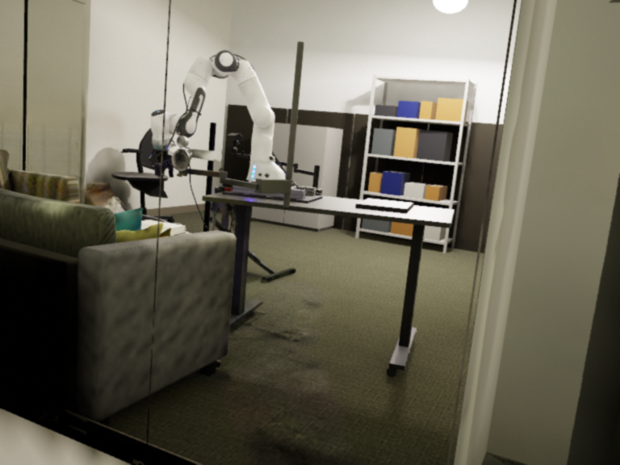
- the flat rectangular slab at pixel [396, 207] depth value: 2.76 m.
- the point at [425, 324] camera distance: 3.53 m.
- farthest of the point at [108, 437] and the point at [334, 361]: The point at [334, 361].
